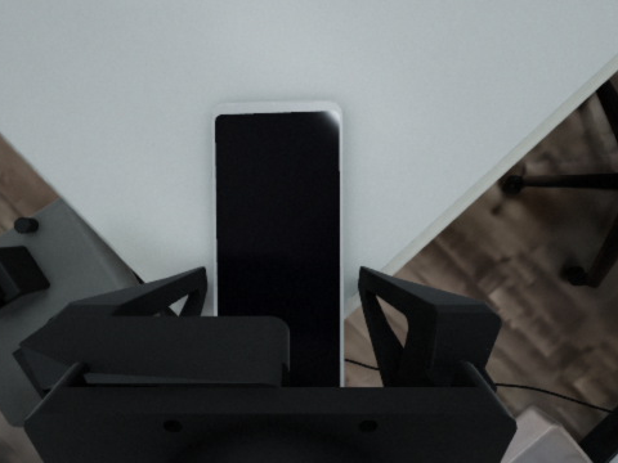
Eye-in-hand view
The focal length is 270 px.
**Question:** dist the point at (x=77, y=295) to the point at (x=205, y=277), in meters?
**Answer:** 0.756 meters

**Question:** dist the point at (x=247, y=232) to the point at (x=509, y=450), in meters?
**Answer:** 1.237 meters

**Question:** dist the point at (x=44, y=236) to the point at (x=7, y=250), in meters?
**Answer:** 0.075 meters

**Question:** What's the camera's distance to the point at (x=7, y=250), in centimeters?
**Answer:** 59.8 centimeters

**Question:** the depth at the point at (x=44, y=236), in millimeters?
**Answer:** 654 millimeters

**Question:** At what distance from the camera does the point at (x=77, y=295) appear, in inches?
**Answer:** 26.2 inches

